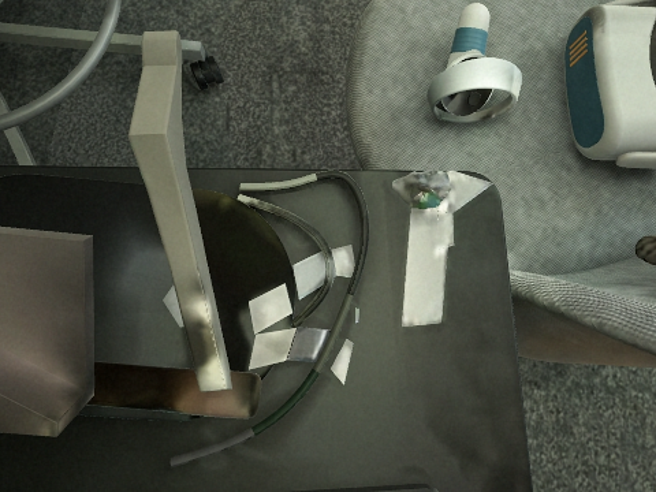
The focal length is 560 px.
Is pixel (450, 484) more remote from the camera than the headset @ (604, 52)? Answer yes or no.
No.

Work out how far pixel (320, 397) is from the camera's viewpoint. [cm]
27.4 centimetres.

If I'm looking through this camera, how far away is the hand controller @ (465, 97) in cm?
61.5 centimetres.

distance camera pixel (40, 81)
[cm]
118.7 centimetres.

Is it the case that pixel (645, 47) lies farther from the camera than pixel (506, 485)? Answer yes or no.
Yes.

I'm trying to tell which is farther from the camera, pixel (346, 489) or pixel (186, 228).
Pixel (346, 489).

Tell me the distance between the hand controller @ (465, 97) and the headset @ (604, 52). [cm]
14.5 centimetres.

